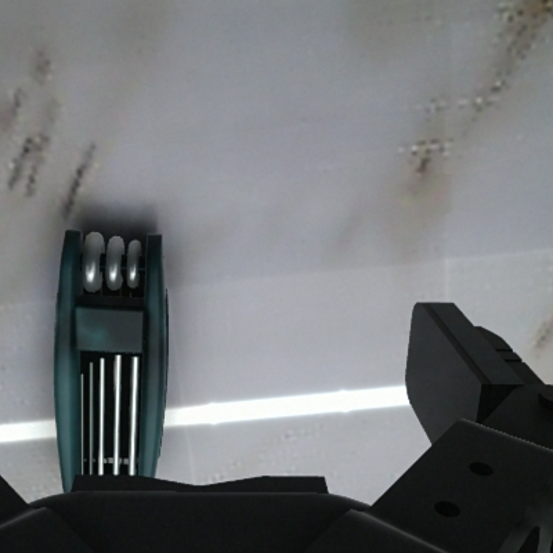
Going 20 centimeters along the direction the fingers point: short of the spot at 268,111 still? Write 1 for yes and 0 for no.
0
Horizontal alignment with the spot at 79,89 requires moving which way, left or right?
left
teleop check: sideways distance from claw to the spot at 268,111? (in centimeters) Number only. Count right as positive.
2.3
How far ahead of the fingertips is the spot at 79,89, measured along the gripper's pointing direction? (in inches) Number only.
4.5
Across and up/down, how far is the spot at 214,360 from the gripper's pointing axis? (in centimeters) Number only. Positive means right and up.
(0.5, -6.4)
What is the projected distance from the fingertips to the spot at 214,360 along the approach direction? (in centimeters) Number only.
11.5
